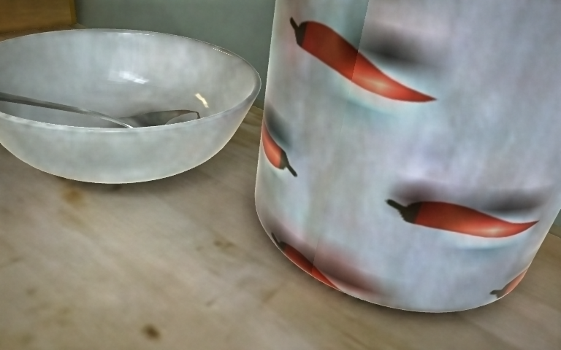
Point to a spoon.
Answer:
[126,122]

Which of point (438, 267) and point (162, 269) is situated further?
point (162, 269)

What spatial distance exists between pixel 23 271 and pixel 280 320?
4.02 inches

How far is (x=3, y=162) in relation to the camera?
0.240 meters

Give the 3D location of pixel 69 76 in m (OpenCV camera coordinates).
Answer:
(-0.129, -0.061, 0.279)

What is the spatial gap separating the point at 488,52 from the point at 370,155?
47 mm

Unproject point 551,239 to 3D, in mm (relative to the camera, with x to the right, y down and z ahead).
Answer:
(143, 34, 240)

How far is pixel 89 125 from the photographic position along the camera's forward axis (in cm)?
26.8

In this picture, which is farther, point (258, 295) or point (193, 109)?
point (193, 109)

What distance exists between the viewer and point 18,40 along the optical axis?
25.4cm

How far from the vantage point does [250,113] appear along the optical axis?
0.331 meters

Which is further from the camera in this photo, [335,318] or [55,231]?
[55,231]

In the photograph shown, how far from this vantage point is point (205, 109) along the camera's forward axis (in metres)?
0.284

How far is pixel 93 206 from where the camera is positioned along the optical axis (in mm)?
217

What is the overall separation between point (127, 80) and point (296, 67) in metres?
0.172

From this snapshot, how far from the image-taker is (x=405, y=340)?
17.1 cm

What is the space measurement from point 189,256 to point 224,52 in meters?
0.140

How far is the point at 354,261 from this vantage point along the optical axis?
17.4cm
